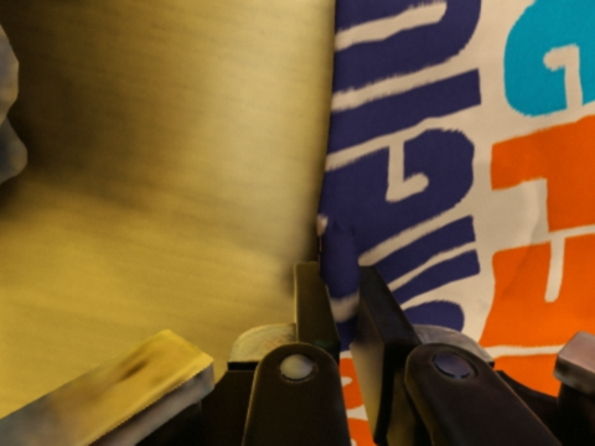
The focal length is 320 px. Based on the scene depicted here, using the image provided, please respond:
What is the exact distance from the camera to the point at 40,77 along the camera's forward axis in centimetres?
8.3

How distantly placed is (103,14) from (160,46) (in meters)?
0.015

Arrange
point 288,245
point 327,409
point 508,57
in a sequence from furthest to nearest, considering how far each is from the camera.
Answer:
point 288,245 > point 508,57 > point 327,409

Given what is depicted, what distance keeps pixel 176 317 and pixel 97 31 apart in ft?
0.277

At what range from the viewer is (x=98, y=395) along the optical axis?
3.4 cm

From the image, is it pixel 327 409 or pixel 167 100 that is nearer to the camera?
pixel 327 409

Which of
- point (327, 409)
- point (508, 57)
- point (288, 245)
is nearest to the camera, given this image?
point (327, 409)

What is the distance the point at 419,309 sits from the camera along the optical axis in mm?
89

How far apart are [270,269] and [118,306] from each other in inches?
2.03

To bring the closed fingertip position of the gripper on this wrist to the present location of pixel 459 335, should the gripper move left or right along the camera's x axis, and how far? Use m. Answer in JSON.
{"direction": "right", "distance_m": 0.021}

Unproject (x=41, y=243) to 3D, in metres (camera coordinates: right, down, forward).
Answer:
(-0.079, 0.006, 0.096)

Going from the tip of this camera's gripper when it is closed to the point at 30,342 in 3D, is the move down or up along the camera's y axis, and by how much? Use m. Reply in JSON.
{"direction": "down", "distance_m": 0.020}

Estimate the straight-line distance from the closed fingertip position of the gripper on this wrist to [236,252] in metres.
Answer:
0.032

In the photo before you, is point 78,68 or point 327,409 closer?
point 327,409

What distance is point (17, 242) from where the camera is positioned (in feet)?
0.314

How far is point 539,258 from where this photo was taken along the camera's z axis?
84mm

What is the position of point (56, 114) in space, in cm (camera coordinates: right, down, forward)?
(-6.6, -3.0, 8.6)

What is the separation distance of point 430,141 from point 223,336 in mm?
86

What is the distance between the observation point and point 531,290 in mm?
87

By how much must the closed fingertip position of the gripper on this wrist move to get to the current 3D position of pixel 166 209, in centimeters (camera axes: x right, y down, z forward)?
(-4.9, -2.5, 0.3)

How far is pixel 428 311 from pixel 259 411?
0.066 meters

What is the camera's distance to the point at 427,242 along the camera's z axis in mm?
84

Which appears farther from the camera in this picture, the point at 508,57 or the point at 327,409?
the point at 508,57

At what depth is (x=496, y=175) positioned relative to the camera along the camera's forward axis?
0.080 meters

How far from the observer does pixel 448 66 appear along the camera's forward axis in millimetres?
75

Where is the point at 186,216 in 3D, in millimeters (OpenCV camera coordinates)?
(-33, -2, 94)

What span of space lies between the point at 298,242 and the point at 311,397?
6.0 cm
